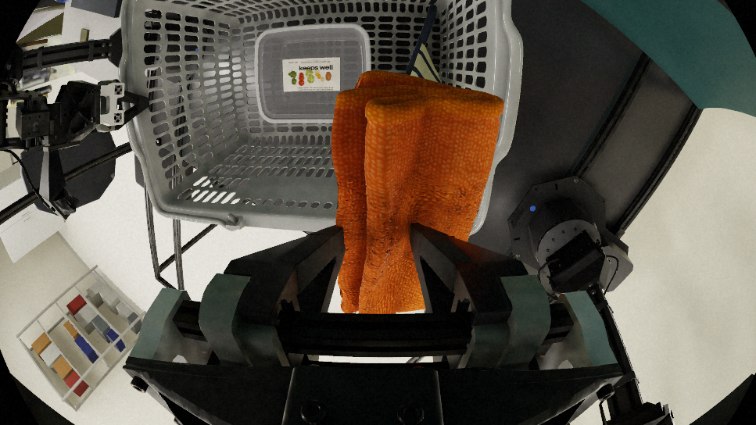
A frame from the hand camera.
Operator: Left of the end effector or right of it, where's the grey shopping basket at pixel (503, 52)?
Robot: right
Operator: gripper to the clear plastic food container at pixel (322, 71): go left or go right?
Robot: left
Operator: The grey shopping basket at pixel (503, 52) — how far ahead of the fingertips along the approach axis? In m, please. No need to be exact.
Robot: 0.16
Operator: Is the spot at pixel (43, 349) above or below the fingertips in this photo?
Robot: below
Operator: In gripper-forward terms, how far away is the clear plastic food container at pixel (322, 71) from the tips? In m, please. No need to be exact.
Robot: 0.33
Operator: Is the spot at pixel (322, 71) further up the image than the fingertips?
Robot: yes
